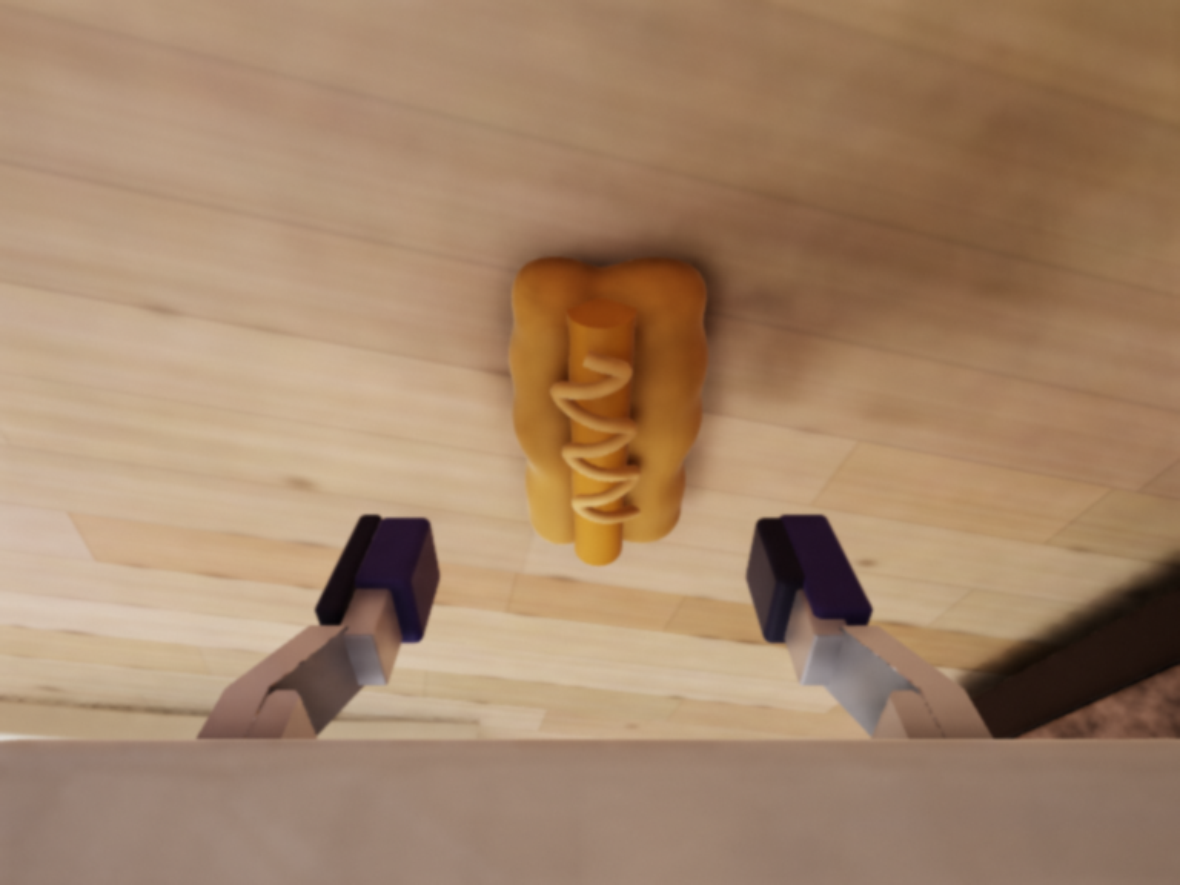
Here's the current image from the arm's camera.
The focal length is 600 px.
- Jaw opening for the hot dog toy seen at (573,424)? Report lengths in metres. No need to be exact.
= 0.05
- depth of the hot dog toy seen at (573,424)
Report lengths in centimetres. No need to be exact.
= 16
